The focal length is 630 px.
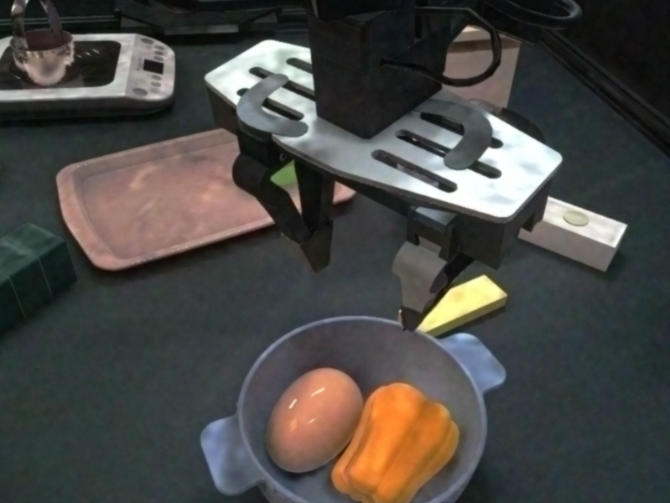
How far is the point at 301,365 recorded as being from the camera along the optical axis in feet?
1.156

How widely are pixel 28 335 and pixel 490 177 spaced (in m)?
0.312

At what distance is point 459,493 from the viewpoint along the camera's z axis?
0.917 feet

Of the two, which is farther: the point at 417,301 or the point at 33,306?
the point at 33,306

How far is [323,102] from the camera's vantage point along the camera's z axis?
0.787 feet

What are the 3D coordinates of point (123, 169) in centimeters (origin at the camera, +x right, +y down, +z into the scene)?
(-18.2, -7.0, 54.9)

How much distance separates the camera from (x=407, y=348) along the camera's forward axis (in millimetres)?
352

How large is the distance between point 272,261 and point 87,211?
0.156 meters

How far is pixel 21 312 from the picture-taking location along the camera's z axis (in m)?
0.408

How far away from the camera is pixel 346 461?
307 mm

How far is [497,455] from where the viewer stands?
1.139 ft

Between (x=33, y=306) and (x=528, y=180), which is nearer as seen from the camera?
(x=528, y=180)

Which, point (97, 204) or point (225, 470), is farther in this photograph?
point (97, 204)

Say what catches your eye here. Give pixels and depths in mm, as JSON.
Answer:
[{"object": "white toy appliance", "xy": [128, 73], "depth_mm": 627}, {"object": "small block", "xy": [558, 235], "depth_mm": 478}, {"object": "brown egg", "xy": [320, 412], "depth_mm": 313}, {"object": "toy food", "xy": [371, 474], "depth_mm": 294}]

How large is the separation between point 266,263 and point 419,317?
206 mm

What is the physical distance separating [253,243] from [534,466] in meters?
0.253

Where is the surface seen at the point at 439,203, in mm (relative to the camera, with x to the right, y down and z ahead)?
(35, -16, 213)

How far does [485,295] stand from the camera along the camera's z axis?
433 millimetres
